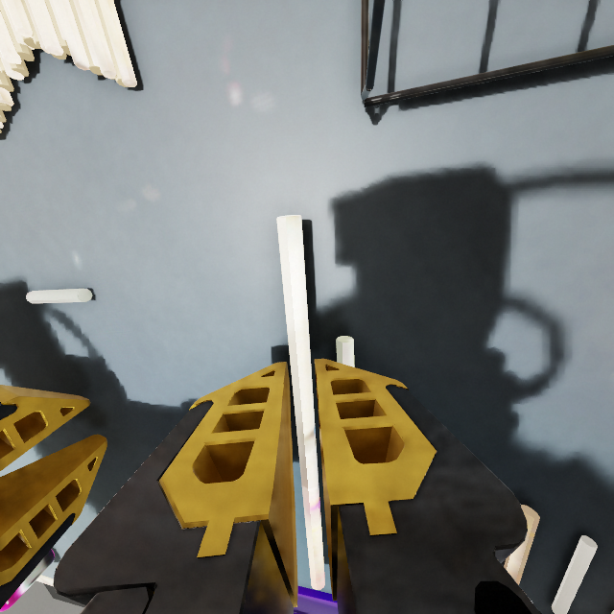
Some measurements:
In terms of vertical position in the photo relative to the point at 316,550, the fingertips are further up.
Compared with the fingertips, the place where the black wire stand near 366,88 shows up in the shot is higher.
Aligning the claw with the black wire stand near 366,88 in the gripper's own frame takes 0.018 m right and 0.090 m up.
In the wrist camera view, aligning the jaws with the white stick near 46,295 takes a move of 0.127 m left and 0.018 m up.
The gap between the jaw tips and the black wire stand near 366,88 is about 0.092 m.
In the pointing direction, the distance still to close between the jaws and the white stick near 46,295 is 0.038 m.
